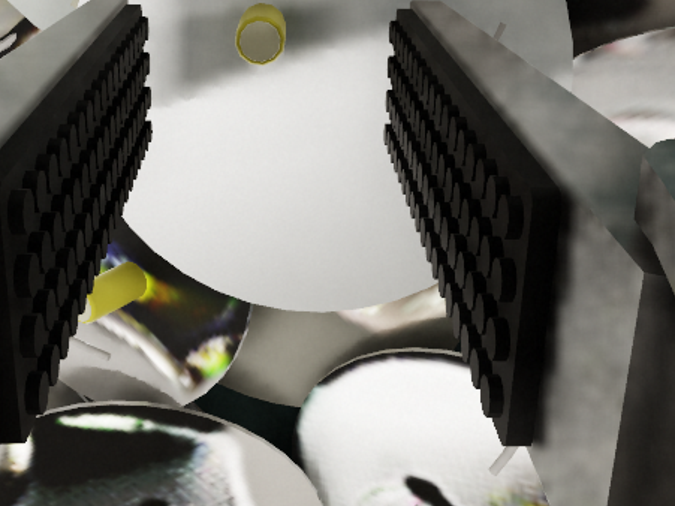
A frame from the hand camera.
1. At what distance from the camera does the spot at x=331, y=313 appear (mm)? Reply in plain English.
The depth of the spot at x=331, y=313 is 183 mm.
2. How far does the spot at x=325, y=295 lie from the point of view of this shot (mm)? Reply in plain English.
The depth of the spot at x=325, y=295 is 162 mm.
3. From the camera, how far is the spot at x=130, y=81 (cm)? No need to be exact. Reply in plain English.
The distance between the lens and the spot at x=130, y=81 is 11 cm.
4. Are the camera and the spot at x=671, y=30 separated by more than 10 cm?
Yes.
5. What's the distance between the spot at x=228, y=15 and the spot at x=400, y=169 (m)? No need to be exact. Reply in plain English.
Measured in 3D, the distance from the spot at x=228, y=15 to the spot at x=400, y=169 is 0.04 m.
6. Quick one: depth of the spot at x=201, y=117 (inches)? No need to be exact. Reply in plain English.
Measured from the camera, the spot at x=201, y=117 is 6 in away.
